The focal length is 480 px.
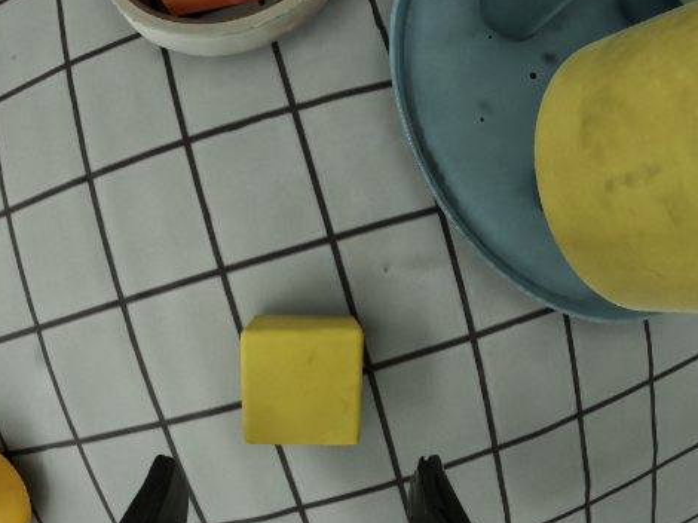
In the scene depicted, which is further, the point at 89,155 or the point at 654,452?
the point at 654,452

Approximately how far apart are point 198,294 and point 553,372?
0.14 meters

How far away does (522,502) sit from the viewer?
0.560ft

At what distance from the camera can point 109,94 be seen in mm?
152

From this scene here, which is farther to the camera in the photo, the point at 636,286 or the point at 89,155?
the point at 89,155

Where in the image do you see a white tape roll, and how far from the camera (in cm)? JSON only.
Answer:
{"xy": [266, 18], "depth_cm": 13.8}

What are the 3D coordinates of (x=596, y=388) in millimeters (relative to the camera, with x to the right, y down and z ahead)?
(101, 50, 172)

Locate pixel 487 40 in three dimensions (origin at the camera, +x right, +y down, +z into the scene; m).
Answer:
(0.052, -0.082, 0.160)

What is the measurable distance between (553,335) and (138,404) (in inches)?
6.17

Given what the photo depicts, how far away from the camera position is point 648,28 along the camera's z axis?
0.249 feet

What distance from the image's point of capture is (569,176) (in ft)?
0.32

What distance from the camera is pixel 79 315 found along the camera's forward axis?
0.508 ft

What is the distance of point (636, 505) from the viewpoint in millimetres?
178

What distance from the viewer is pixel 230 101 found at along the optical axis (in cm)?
15.6

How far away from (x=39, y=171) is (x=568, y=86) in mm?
174

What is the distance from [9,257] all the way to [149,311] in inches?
2.49

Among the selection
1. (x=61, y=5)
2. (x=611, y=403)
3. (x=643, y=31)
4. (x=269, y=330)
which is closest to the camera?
(x=643, y=31)

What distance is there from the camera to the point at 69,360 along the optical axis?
0.507 ft

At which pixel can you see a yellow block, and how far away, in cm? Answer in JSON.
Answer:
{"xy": [321, 370], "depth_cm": 12.7}
